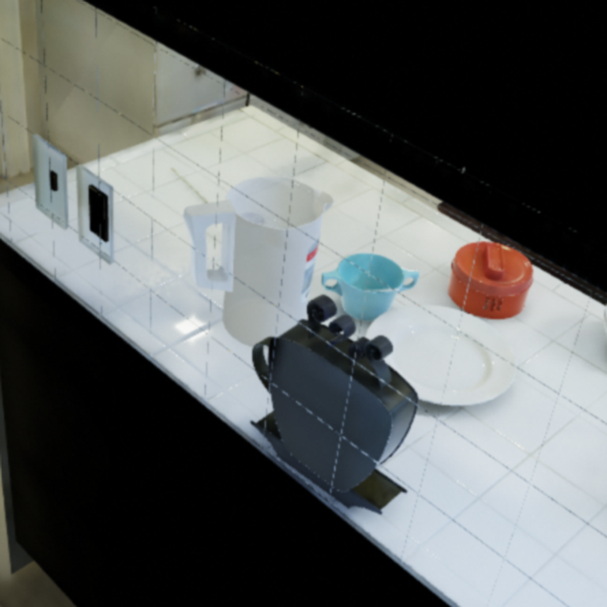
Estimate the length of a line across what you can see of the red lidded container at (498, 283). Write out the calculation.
Physical span: about 11.8 cm
Edges: (451, 267), (527, 293)
Apparent span = sqrt((527 - 451)^2 + (293 - 267)^2) = 80 px
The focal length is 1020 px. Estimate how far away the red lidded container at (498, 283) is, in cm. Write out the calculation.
Distance from the camera = focal length * physical span / apparent span = 1020 * 11.8 / 80 = 150.4 cm
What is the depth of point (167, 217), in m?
1.651
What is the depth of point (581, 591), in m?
1.140
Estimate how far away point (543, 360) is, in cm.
146.1
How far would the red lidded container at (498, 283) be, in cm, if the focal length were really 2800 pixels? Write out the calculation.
Distance from the camera = focal length * physical span / apparent span = 2800 * 11.8 / 80 = 413.0 cm
